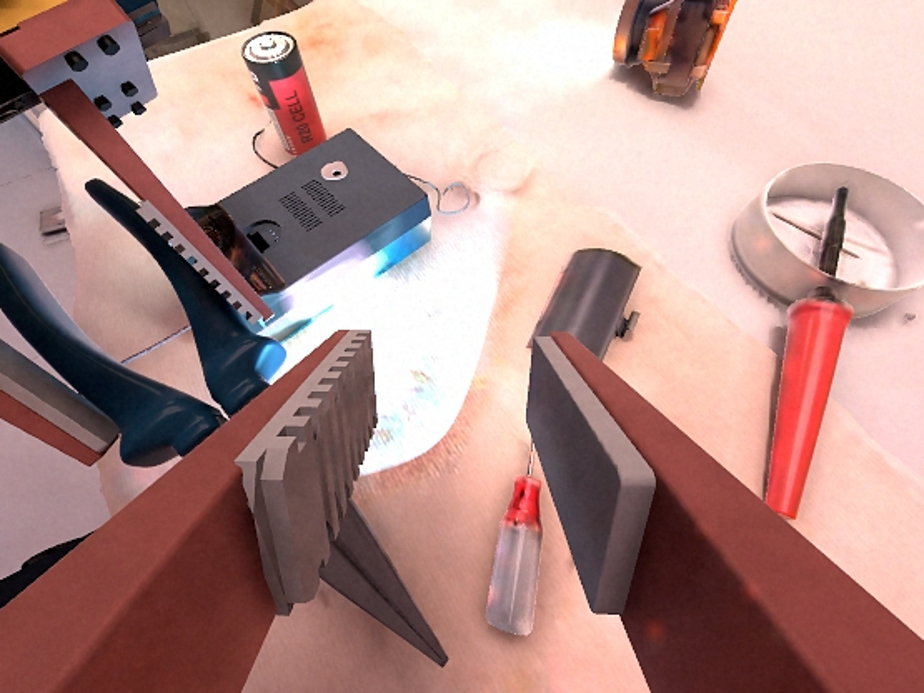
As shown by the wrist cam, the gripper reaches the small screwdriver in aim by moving down.
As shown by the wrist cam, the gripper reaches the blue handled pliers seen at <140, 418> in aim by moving down.
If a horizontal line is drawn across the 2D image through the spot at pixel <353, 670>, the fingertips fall above it.
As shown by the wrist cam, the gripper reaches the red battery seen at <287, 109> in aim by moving up.
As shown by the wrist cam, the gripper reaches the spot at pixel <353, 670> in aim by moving down.
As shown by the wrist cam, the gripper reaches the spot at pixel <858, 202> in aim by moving up.
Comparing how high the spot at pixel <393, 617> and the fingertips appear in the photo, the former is lower.
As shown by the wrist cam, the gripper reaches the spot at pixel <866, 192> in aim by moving up.
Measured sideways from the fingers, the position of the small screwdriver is 0.022 meters to the right.
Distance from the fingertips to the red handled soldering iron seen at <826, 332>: 0.202 meters.
